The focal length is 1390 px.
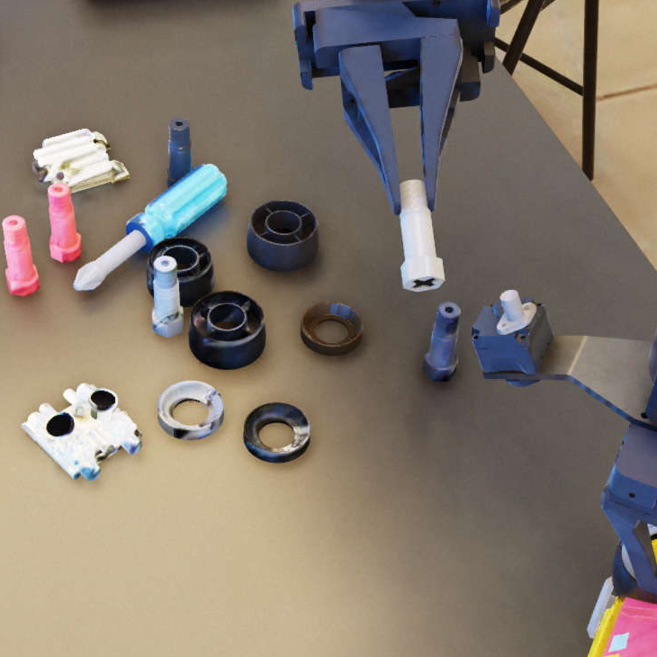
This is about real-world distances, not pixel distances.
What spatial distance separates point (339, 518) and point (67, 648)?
0.16 metres

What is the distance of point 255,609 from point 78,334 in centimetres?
22.5

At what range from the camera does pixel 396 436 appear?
2.655 ft

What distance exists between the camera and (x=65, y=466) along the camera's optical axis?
2.545 feet

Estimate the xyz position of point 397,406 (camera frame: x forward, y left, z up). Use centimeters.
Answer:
(82.5, -4.1, -4.6)

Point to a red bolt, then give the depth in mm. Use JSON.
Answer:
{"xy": [15, 278], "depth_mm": 865}

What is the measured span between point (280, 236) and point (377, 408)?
139mm

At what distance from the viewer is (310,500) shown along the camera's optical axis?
2.538 ft

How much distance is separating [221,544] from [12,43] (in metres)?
0.48

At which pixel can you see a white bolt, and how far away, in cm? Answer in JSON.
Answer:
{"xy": [412, 196], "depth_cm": 68.4}

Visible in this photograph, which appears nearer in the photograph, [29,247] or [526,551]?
[526,551]

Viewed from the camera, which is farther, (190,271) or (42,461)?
(190,271)

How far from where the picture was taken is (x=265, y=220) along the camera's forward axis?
36.11 inches

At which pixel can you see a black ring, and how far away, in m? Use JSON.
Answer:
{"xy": [255, 421], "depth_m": 0.806}

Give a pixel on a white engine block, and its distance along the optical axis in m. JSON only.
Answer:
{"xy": [112, 431], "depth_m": 0.782}

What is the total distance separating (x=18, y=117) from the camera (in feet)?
3.27

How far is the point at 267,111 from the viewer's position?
1.01m

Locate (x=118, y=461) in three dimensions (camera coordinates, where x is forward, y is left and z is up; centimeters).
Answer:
(78.6, 11.9, -7.5)

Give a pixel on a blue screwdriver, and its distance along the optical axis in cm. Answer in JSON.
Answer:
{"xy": [188, 207], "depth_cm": 90.6}

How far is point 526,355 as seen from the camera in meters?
0.57

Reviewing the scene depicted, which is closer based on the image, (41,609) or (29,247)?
(41,609)

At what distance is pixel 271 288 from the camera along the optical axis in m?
0.89
